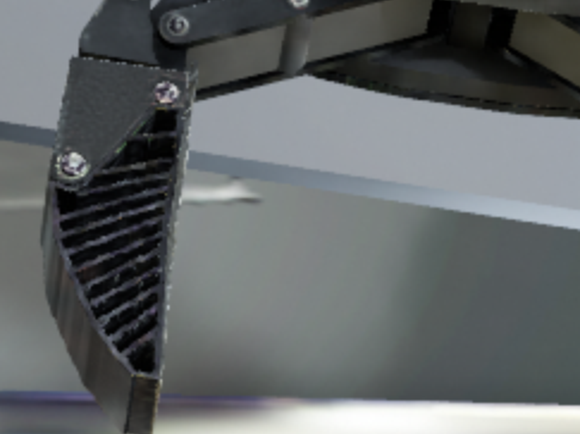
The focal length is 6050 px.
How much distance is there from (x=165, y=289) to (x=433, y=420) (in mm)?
181

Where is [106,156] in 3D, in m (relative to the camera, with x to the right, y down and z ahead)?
(-0.036, -0.012, 1.200)

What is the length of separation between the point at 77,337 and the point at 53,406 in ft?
0.532

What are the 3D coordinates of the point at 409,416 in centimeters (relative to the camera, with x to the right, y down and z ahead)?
(2.7, 4.5, 135.6)

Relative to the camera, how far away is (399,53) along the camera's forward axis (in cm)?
125.0

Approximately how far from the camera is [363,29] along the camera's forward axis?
1.237 metres

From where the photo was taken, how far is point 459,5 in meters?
1.238

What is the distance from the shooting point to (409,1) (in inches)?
48.54

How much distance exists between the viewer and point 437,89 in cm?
125.5

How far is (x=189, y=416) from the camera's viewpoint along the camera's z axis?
1358 millimetres

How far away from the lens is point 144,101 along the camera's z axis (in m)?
1.207

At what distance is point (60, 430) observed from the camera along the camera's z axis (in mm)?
1361

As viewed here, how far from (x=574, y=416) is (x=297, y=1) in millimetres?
173

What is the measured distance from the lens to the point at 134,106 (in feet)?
3.957

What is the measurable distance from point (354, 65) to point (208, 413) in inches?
5.25

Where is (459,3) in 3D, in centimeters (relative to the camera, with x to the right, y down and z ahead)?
(3.5, -4.4, 123.7)
